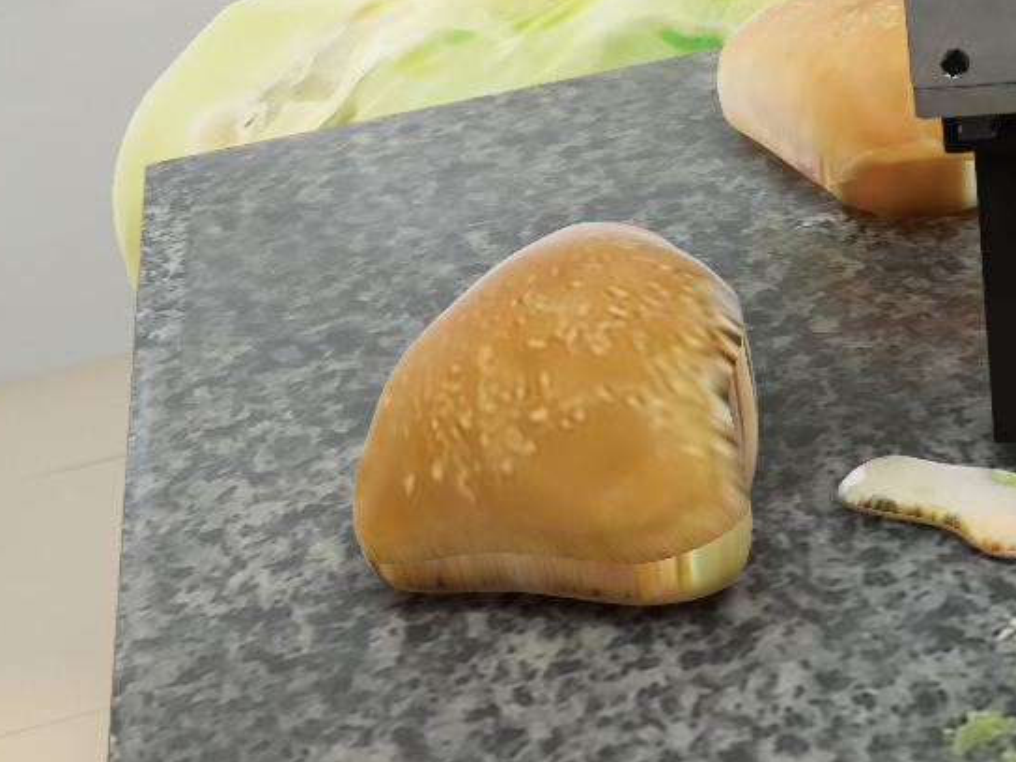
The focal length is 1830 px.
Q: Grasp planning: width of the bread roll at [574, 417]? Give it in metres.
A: 0.085 metres.
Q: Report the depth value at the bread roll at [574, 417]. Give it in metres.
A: 0.381 metres.
